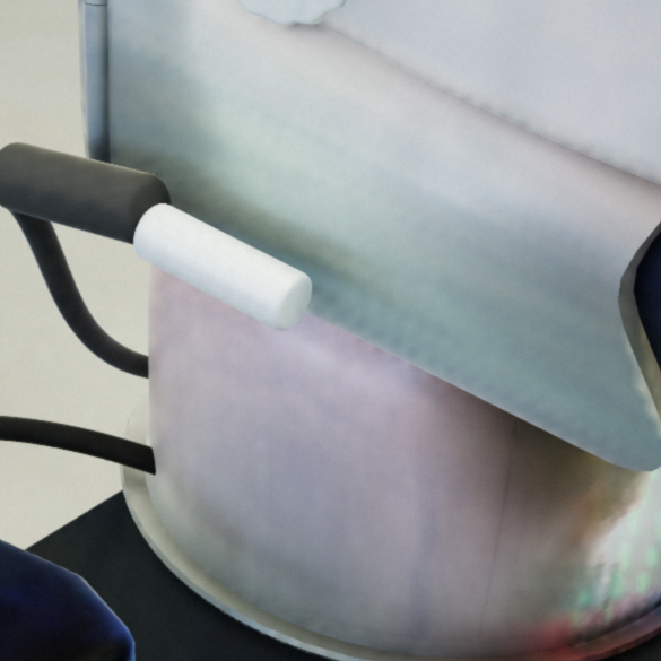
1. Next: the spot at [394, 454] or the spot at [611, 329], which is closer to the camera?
the spot at [611, 329]
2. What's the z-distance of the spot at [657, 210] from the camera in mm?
113mm
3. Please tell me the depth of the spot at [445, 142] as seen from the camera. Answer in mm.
122mm
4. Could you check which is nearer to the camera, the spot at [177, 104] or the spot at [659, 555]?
the spot at [177, 104]
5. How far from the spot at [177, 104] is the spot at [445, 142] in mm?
31mm
